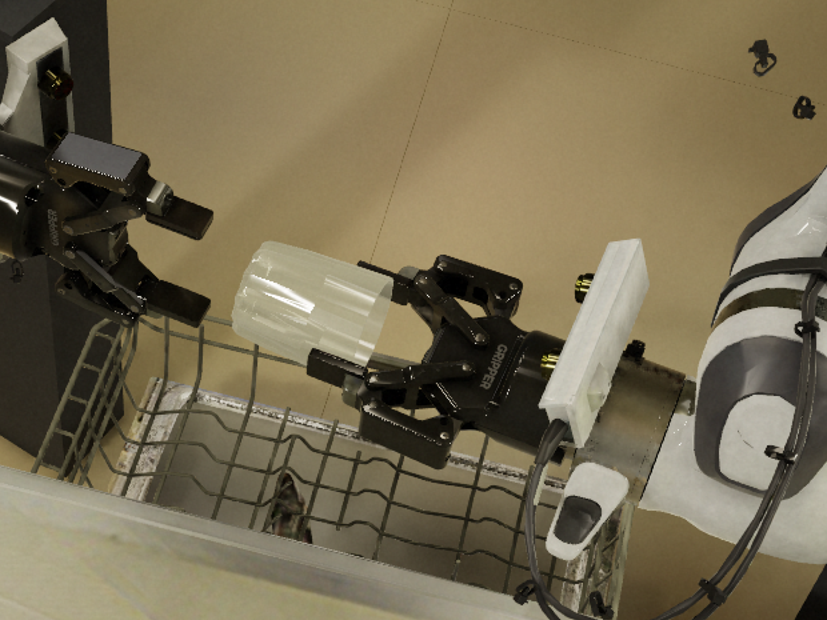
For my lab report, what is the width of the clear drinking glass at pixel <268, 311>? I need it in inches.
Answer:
Side to side, the width of the clear drinking glass at pixel <268, 311> is about 2.7 inches.
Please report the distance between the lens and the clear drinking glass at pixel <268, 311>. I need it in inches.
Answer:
From where the picture was taken, the clear drinking glass at pixel <268, 311> is about 45.4 inches away.
